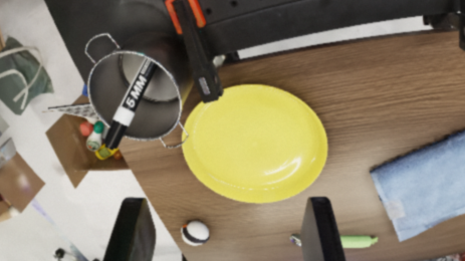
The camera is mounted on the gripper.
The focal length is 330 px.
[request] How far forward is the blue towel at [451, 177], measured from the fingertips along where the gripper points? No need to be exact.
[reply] 21 cm
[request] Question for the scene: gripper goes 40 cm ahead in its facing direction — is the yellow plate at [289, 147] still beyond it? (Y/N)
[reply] N
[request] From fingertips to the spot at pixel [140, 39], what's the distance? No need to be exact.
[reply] 23 cm
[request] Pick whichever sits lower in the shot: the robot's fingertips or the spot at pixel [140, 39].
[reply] the robot's fingertips
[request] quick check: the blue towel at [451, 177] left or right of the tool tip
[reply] right
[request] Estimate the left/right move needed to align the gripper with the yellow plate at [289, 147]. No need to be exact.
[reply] right: 7 cm
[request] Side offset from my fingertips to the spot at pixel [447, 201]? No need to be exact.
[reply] right: 32 cm
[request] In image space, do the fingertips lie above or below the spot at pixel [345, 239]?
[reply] above
